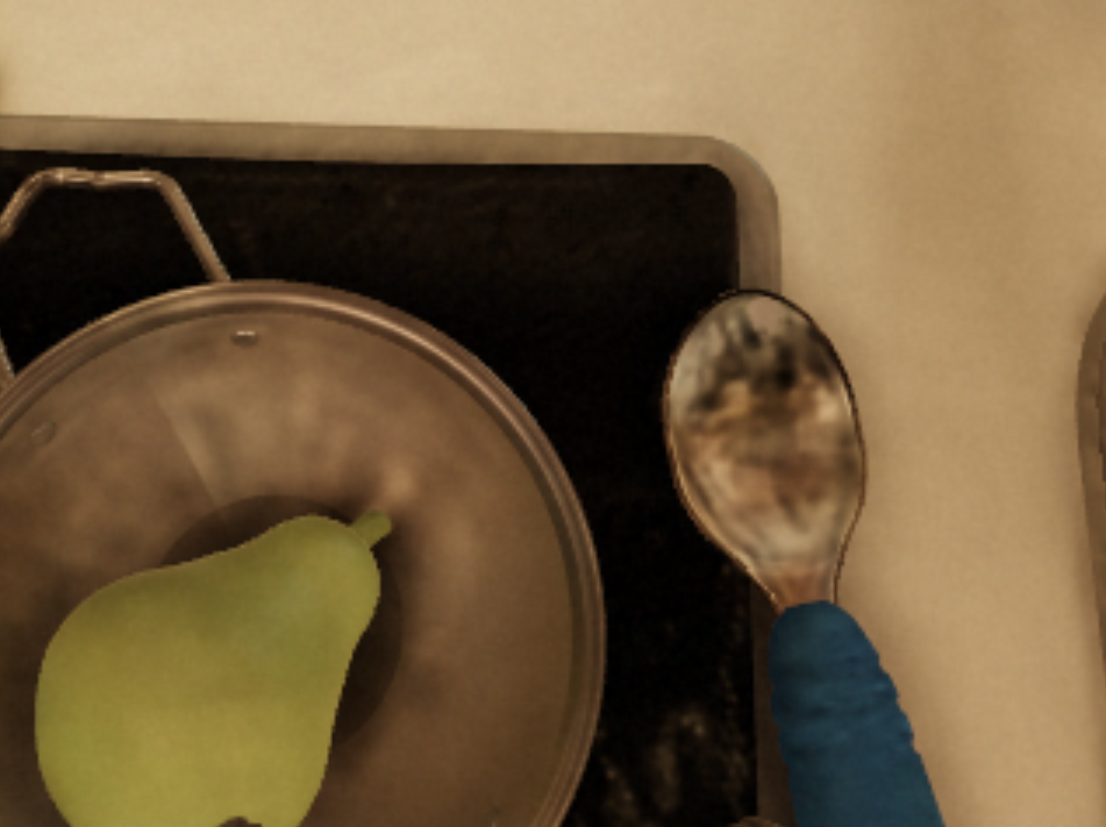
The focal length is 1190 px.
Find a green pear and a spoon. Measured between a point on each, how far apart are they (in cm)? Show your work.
Green pear: at (218, 650), depth ≈ 14.6 cm
Spoon: at (804, 444), depth ≈ 19.2 cm
Difference across the image ≈ 8.9 cm
Depth difference = 19.2 − 14.6 = 4.6 cm
Straight-line distance = √(difference across the image² + depth difference²) = √(8.9² + 4.6²) = 10.0 cm
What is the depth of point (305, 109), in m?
0.216
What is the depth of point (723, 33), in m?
0.220
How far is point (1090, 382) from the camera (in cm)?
19.9
